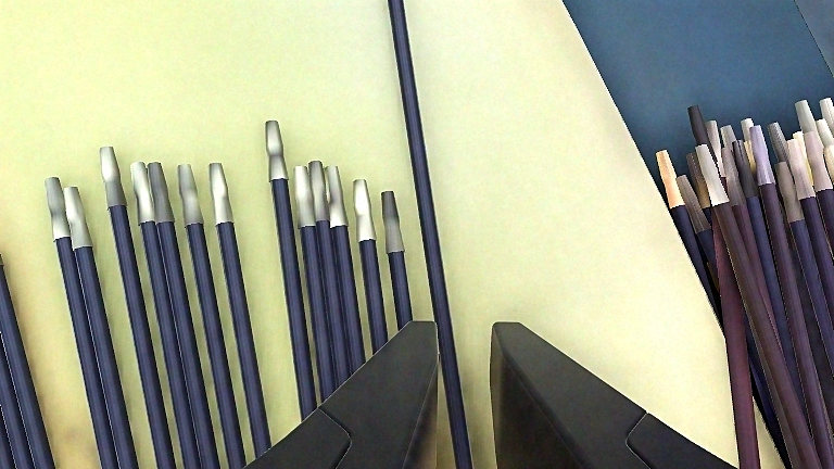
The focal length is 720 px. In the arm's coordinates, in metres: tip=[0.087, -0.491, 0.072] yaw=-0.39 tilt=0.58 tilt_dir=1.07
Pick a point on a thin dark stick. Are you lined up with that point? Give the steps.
Thin dark stick: pixel (417, 161)
Going straight down, the gripper lands at: (457, 356)
Gap right in the image ≈ -0.007 m
Gap up in the image ≈ 0.033 m
Image right, in the arm's axes = (cos(yaw), sin(yaw)) = (cos(-0.39), sin(-0.39)) = (0.925, -0.380)
Image up, in the arm's axes = (-sin(yaw), cos(yaw)) = (0.380, 0.925)
Move = gap right · image right + gap up · image up = -0.007 · (0.925, -0.380) + 0.033 · (0.380, 0.925) = (0.006, 0.033) m
Target = tip + move = (0.087, -0.491) + (0.006, 0.033) = (0.093, -0.458) m
Length of the move = √(0.006² + 0.033²) = 0.034 m
Lined up (within 0.02 m)? 0.034 ≥ 0.02, so no
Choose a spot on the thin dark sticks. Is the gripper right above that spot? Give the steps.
Thin dark sticks: pixel (774, 311)
Going straight down, the gripper lands at: (457, 356)
Gap right in the image ≈ 0.054 m
Gap up in the image ≈ 0.009 m
Image right, in the arm's axes = (cos(yaw), sin(yaw)) = (cos(-0.39), sin(-0.39)) = (0.925, -0.380)
Image up, in the arm's axes = (-sin(yaw), cos(yaw)) = (0.380, 0.925)
Move = gap right · image right + gap up · image up = 0.054 · (0.925, -0.380) + 0.009 · (0.380, 0.925) = (0.053, -0.012) m
Target = tip + move = (0.087, -0.491) + (0.053, -0.012) = (0.140, -0.503) m
Length of the move = √(0.053² + (-0.012)²) = 0.054 m
Lined up (within 0.02 m)? 0.054 ≥ 0.02, so no
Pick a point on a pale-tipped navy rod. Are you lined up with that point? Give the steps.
Pale-tipped navy rod: pixel (276, 154)
Going straight down, the gripper lands at: (457, 356)
Gap right in the image ≈ -0.030 m
Gap up in the image ≈ 0.033 m
Image right, in the arm's axes = (cos(yaw), sin(yaw)) = (cos(-0.39), sin(-0.39)) = (0.925, -0.380)
Image up, in the arm's axes = (-sin(yaw), cos(yaw)) = (0.380, 0.925)
Move = gap right · image right + gap up · image up = -0.030 · (0.925, -0.380) + 0.033 · (0.380, 0.925) = (-0.015, 0.042) m
Target = tip + move = (0.087, -0.491) + (-0.015, 0.042) = (0.072, -0.449) m
Length of the move = √((-0.015)² + 0.042²) = 0.045 m
Lined up (within 0.02 m)? 0.045 ≥ 0.02, so no
